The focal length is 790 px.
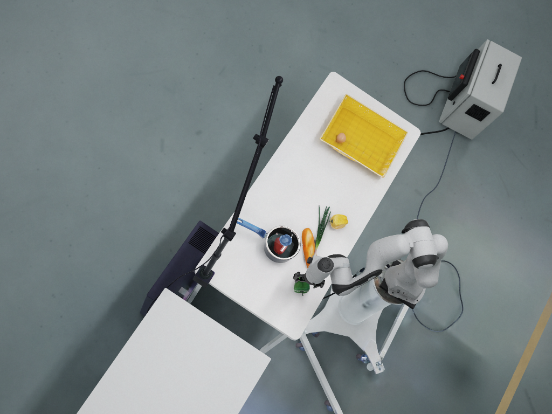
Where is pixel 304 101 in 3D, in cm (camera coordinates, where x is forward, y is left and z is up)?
(511.2, -18.6, 68.1)

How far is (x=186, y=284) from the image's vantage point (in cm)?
407.3

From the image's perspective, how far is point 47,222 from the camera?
4.431 metres

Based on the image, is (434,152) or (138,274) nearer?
(138,274)

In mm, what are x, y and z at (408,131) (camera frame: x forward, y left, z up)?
(4333, -728, 412)

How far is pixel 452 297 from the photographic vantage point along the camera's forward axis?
192.66 inches

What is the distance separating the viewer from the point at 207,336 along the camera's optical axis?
3674 mm

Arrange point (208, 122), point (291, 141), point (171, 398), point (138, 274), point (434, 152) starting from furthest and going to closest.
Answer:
point (434, 152) → point (208, 122) → point (138, 274) → point (291, 141) → point (171, 398)

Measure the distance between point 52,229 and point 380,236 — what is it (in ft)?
6.444

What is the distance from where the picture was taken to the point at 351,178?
13.598 feet

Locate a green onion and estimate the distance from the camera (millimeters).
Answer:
(318, 236), 3967 millimeters

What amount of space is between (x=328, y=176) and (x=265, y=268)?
618mm

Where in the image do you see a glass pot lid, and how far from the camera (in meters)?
(285,242), 3.797 meters

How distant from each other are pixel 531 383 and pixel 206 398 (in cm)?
226.8

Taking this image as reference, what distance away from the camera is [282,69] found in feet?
16.907

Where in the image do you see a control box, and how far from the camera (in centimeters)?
[490, 98], 493.1 centimeters

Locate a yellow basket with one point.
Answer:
[378,144]

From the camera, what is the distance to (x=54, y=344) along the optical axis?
13.834 feet

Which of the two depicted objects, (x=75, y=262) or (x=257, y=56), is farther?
(x=257, y=56)

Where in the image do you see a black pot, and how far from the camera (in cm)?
(243, 223), 380.1 cm

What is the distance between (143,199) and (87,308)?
71.3 centimetres

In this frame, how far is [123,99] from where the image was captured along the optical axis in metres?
4.801
